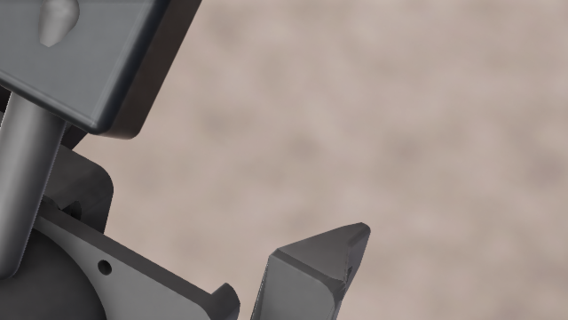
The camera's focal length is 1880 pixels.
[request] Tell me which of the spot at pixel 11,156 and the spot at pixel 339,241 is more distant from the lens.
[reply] The spot at pixel 339,241
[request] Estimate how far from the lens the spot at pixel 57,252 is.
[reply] 44.8 centimeters
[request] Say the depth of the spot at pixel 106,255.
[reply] 44.4 centimeters
